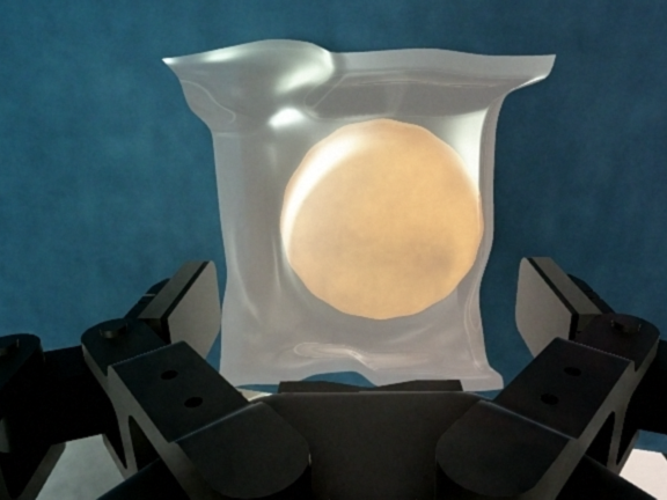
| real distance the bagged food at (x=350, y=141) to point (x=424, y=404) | 4 inches |
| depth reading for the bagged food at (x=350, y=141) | 6 inches |
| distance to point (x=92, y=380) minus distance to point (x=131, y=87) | -3 inches |
